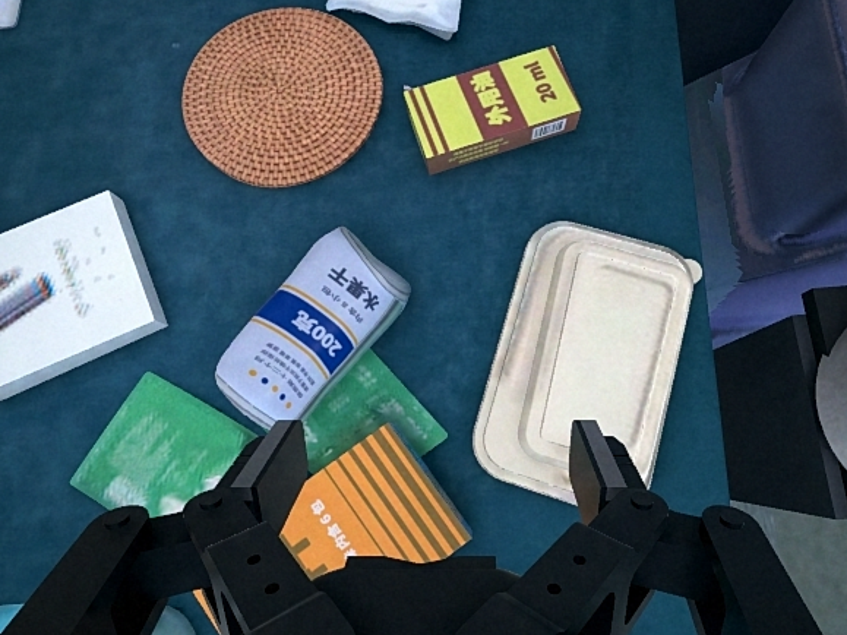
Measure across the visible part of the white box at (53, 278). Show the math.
Physical size ≈ 11.2 cm
Edges: (30, 222), (87, 362)
Size in the image = √((87 − 30)² + (362 − 222)²) = 151 px
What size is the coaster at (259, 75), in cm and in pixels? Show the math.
Physical size ≈ 15.6 cm
Edges: (213, 165), (350, 28)
Size in the image = √((350 − 213)² + (165 − 28)²) = 194 px
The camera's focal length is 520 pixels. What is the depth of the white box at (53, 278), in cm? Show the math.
Distance = focal length × physical size ÷ size in the image = 520 × 11.2 ÷ 151 = 38.6 cm
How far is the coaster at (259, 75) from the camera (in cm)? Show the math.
Distance = focal length × physical size ÷ size in the image = 520 × 15.6 ÷ 194 = 41.8 cm
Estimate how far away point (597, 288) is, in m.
0.35
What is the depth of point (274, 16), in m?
0.42
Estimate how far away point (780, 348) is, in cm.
38.9
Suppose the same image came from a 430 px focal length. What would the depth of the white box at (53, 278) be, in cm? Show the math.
Distance = focal length × physical size ÷ size in the image = 430 × 11.2 ÷ 151 = 31.9 cm
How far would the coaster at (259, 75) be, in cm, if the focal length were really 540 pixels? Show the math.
Distance = focal length × physical size ÷ size in the image = 540 × 15.6 ÷ 194 = 43.4 cm
